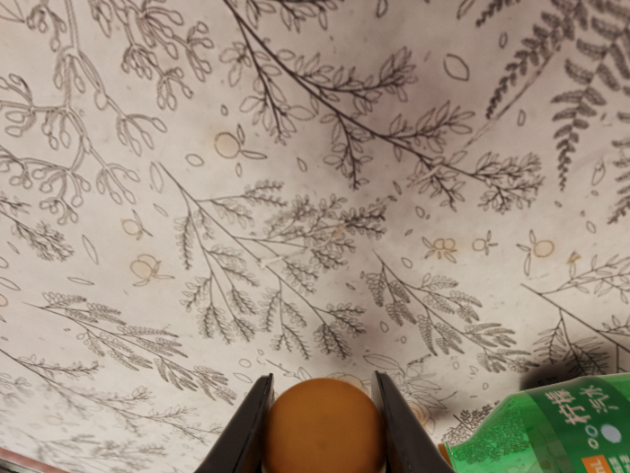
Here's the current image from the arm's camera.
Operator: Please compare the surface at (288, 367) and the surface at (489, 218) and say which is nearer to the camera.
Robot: the surface at (489, 218)
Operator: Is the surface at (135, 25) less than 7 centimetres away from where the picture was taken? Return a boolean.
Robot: false
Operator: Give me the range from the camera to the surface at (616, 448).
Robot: approximately 12.3 centimetres
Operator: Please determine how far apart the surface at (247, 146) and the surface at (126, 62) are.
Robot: approximately 4.5 centimetres
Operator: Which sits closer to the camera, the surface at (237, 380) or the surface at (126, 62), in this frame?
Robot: the surface at (126, 62)
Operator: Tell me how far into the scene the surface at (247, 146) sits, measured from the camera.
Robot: approximately 11.7 centimetres
